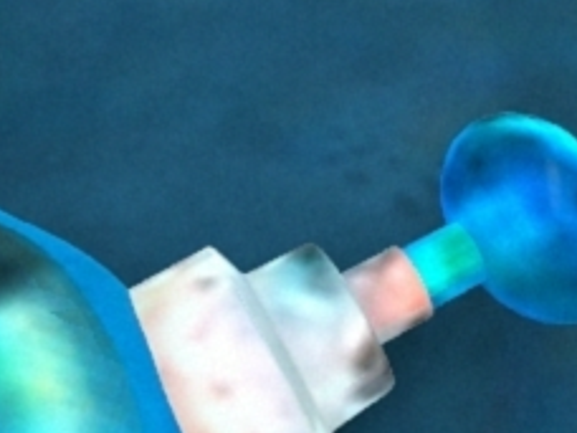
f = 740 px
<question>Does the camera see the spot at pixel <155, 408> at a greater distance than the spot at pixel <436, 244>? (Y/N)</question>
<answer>N</answer>
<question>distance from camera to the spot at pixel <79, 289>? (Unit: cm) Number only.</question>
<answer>8.1</answer>
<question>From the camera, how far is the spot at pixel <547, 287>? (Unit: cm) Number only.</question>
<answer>9.1</answer>
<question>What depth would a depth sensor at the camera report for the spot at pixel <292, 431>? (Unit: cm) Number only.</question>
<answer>8.2</answer>
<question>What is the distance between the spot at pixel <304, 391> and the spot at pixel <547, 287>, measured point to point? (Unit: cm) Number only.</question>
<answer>3.3</answer>
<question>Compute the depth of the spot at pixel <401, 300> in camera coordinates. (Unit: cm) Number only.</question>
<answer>9.5</answer>
